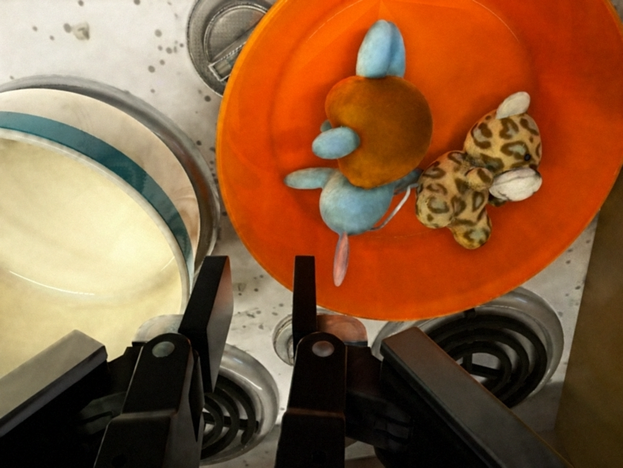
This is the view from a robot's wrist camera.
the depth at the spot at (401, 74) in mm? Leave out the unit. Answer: 187
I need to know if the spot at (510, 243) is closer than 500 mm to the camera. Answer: Yes
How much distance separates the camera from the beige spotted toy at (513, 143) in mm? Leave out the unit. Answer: 191
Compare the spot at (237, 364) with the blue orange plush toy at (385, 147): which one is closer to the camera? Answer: blue orange plush toy at (385, 147)
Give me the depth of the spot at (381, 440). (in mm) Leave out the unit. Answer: 106
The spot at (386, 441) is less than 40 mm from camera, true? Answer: No
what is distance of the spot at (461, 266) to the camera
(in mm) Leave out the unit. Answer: 235
